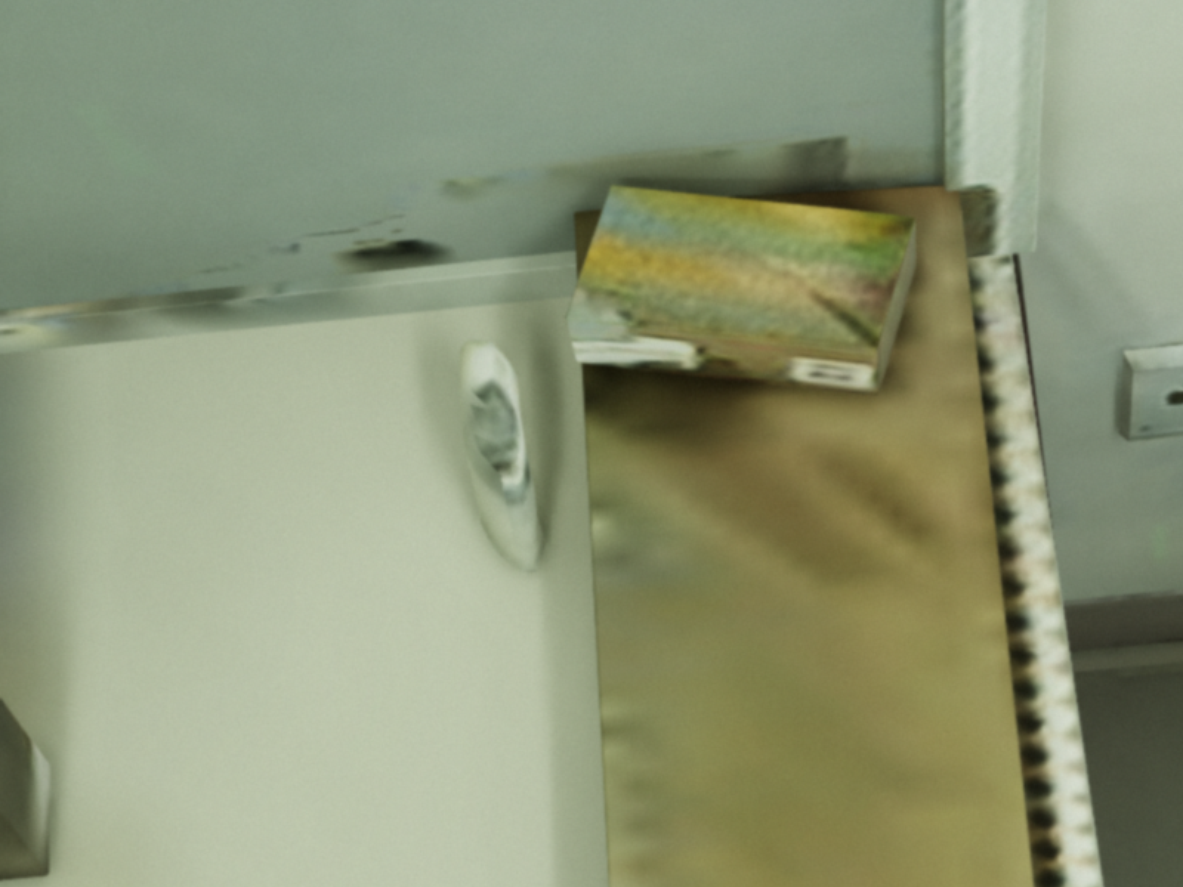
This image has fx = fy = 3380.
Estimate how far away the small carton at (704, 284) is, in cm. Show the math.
True span ≈ 15.6 cm
Endpoints: (581, 271), (904, 307)
Span in the image = √((904 − 581)² + (307 − 271)²) = 325 px
Depth = focal length × true span / span in the image = 3380 × 15.6 / 325 = 162.2 cm
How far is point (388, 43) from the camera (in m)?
1.518
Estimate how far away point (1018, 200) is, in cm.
170.3
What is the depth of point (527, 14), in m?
1.509
